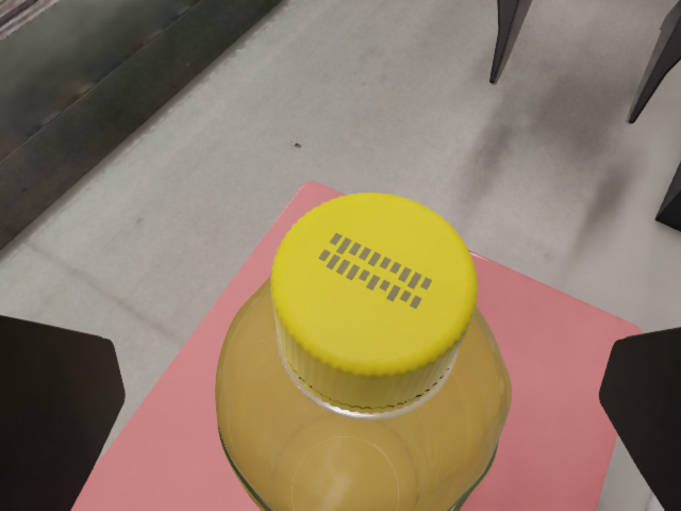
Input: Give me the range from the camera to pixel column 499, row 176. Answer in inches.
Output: 19.8 in.
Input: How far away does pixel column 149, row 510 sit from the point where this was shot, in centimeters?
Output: 26.8 cm.
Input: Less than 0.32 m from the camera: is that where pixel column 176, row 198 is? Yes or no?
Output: No.
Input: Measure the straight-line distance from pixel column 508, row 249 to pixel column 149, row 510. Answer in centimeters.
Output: 32.7 cm.
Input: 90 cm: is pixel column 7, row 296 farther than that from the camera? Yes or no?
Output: No.
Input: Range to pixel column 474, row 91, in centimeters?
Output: 55.7 cm.
